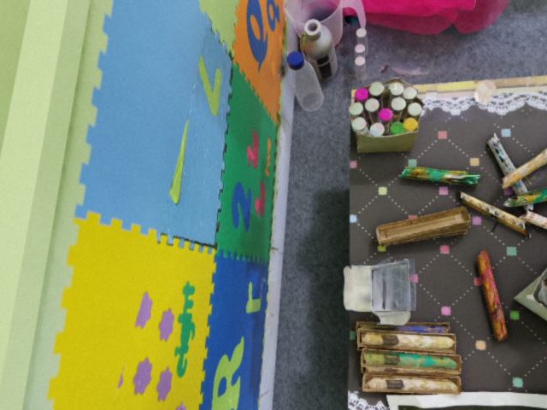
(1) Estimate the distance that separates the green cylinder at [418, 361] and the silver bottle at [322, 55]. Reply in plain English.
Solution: approx 64.7cm
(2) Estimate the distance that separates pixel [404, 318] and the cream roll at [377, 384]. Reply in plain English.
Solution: approx 13.0cm
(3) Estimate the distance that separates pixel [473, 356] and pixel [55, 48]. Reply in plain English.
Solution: approx 67.9cm
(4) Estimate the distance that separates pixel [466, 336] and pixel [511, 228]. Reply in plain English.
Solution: approx 18.3cm
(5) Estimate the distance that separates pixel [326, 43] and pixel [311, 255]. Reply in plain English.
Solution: approx 46.8cm
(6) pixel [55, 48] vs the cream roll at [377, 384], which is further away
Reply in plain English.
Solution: The cream roll at [377, 384] sits farther back.
